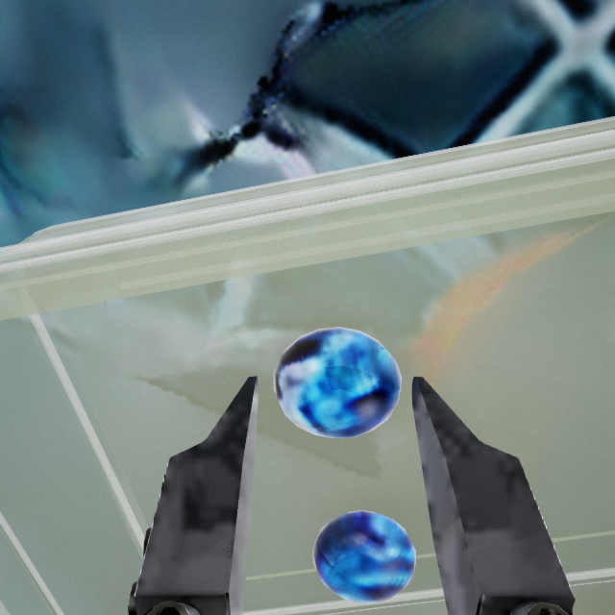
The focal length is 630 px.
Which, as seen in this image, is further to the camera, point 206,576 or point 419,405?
point 419,405

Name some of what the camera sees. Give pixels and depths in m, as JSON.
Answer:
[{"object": "blue ball", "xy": [319, 387], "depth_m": 0.133}]

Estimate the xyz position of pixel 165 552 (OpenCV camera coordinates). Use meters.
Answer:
(-0.020, 0.035, 0.089)

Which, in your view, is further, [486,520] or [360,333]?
[360,333]

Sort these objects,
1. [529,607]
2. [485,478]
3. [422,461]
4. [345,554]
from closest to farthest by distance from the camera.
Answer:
[529,607] < [485,478] < [422,461] < [345,554]

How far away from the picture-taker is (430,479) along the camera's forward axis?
118 mm

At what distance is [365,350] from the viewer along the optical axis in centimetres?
13.4

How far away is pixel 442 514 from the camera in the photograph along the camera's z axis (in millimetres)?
107

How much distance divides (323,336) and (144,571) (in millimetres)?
63

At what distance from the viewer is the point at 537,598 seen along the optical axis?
83 millimetres

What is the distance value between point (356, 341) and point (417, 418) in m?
0.021

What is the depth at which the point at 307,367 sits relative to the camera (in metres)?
0.134

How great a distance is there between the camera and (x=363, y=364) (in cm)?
13.3

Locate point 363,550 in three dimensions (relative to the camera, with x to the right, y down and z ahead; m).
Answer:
(0.014, 0.062, 0.161)

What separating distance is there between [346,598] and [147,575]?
3.86 inches

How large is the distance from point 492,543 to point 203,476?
0.150 ft

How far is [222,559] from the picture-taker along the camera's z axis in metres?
0.088

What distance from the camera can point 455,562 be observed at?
97mm
